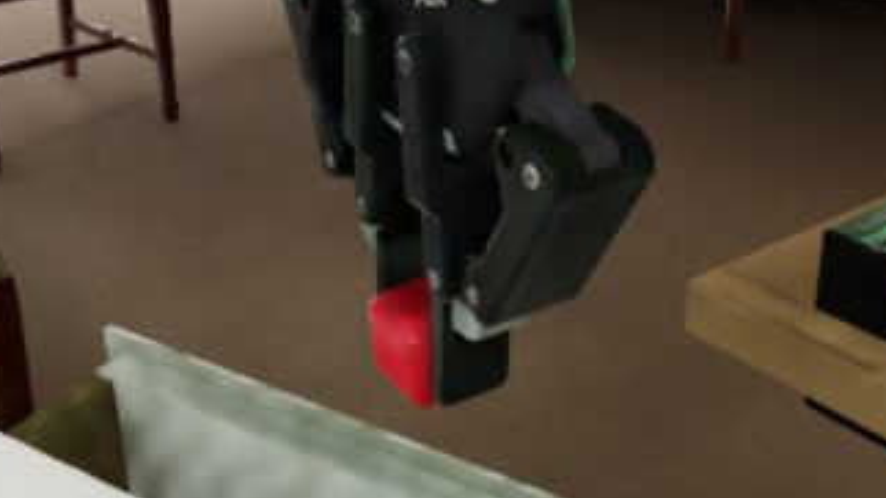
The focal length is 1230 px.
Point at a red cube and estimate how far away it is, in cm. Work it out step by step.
Position in the image: (408, 345)
Opposite edges: (397, 286), (405, 395)
Size in pixels = √((405 - 397)² + (395 - 286)²) = 109 px
Actual size ≈ 3.0 cm
Depth = focal length · actual size / size in pixels = 1230 · 3.0 / 109 = 33.9 cm
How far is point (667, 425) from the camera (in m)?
1.792
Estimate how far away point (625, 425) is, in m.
1.792
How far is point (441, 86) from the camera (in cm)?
28.0
